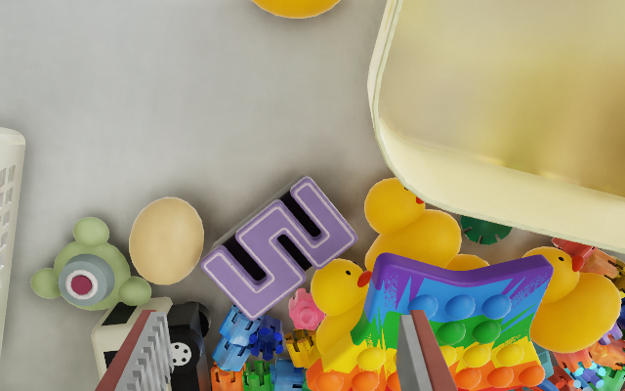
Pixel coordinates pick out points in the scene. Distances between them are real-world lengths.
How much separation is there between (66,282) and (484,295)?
0.656ft

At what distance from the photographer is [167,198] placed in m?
0.243

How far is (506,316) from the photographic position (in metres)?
0.237

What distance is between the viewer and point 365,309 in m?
0.230

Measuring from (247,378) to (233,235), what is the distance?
0.284 ft

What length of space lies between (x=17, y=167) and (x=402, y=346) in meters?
0.209

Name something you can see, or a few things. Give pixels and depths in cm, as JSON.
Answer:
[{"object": "purple number toy", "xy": [266, 242], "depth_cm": 23.9}, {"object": "beige toy egg", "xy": [165, 238], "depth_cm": 23.2}, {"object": "pale green toy", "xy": [89, 281], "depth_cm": 24.8}]

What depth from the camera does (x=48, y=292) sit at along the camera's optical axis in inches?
10.12

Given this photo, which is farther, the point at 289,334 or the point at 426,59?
the point at 289,334

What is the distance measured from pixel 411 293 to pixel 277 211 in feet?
0.234

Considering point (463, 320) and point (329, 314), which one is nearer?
point (463, 320)

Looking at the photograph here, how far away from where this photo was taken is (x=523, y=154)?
264 mm

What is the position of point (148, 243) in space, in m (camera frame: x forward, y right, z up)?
(0.232, -0.076, -0.022)

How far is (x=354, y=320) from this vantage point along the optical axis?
248 mm

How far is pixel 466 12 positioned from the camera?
0.246 m

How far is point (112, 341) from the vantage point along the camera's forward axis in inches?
9.43

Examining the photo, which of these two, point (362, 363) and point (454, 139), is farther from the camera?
point (454, 139)

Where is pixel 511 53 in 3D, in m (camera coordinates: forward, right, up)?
(0.251, 0.099, 0.071)
